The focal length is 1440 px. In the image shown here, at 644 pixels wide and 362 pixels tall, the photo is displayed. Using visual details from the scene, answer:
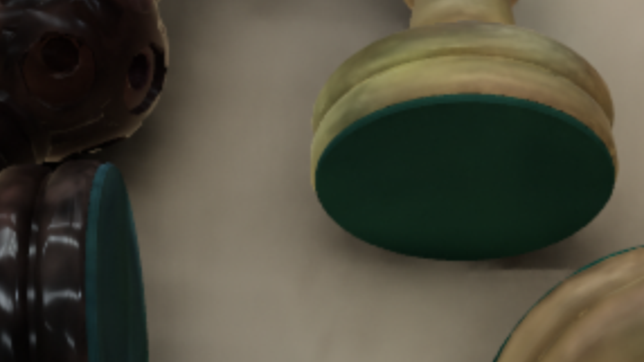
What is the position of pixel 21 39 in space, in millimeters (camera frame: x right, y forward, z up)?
(-28, 134, 13)

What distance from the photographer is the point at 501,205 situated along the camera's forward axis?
13.4 cm

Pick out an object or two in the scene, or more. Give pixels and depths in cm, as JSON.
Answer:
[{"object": "light chessman", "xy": [514, 165], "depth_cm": 12.8}]

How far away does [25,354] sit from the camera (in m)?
0.11

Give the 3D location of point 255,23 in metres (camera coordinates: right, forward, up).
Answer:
(-0.008, 0.163, 0.018)

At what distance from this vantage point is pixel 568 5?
0.550ft

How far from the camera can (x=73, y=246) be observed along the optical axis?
0.11 meters

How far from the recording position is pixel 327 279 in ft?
0.47

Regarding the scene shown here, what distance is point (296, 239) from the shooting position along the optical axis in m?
0.14

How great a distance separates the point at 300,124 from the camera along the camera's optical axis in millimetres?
154

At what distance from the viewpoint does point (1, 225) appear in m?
0.11

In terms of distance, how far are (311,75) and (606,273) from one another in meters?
0.06
